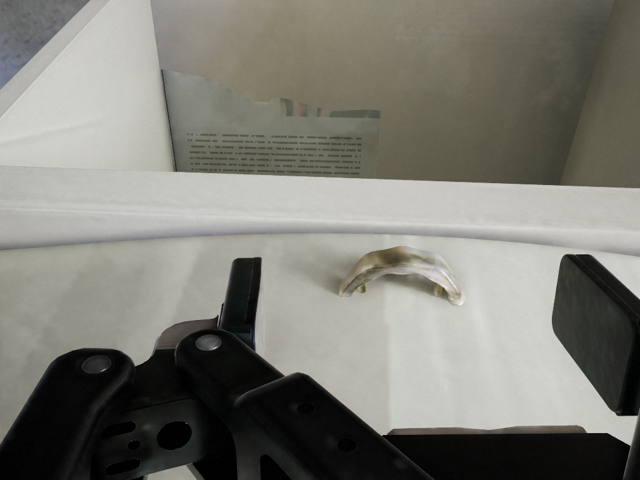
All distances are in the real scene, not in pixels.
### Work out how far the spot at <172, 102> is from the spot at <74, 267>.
Measured in 3D, the distance from the spot at <172, 102> to the spot at <74, 267> is 0.409 m.

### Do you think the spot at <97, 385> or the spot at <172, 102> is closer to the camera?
In this photo, of the spot at <97, 385> and the spot at <172, 102>, the one closer to the camera is the spot at <97, 385>.

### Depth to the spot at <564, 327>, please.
The spot at <564, 327> appears at a camera distance of 0.159 m.

